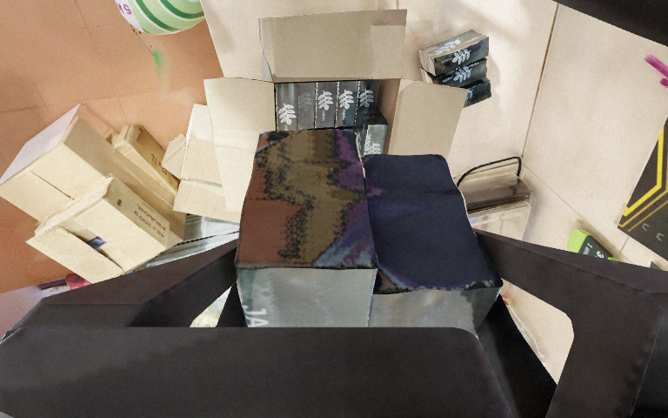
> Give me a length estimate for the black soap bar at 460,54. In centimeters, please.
12.0 centimeters
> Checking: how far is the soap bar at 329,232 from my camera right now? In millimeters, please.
103 millimeters
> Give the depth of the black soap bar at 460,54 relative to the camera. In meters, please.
0.672 meters
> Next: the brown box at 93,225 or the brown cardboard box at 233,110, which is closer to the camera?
The brown cardboard box
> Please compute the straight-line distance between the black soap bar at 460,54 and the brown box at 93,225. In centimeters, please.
123.9 centimeters
